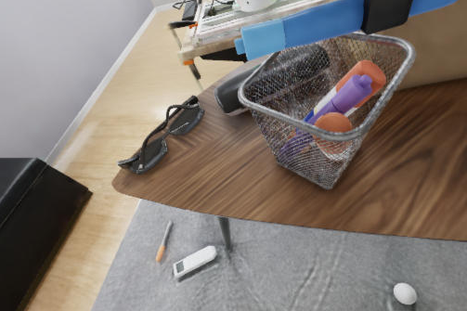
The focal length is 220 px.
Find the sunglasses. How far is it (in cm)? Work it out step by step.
Position in the image: (136, 163)
Edges: (130, 169), (198, 100)
Span in pixels = √((198 - 130)² + (169 - 100)²) = 97 px
Physical span ≈ 13.7 cm
Depth = focal length · physical span / span in pixels = 220 · 13.7 / 97 = 31.1 cm
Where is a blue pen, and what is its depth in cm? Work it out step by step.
Position in the image: (323, 29)
Edges: (285, 33), (363, 10)
Span in pixels = √((363 - 285)² + (33 - 10)²) = 81 px
Physical span ≈ 4.1 cm
Depth = focal length · physical span / span in pixels = 220 · 4.1 / 81 = 11.1 cm
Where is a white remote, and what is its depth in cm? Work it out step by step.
Position in the image: (202, 257)
Edges: (173, 271), (216, 250)
Span in pixels = √((216 - 173)² + (271 - 250)²) = 48 px
Physical span ≈ 14.1 cm
Depth = focal length · physical span / span in pixels = 220 · 14.1 / 48 = 64.6 cm
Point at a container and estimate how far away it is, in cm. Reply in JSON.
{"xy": [281, 117], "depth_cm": 14.7}
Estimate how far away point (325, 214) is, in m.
0.215
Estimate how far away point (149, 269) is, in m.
0.714
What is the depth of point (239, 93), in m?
0.170
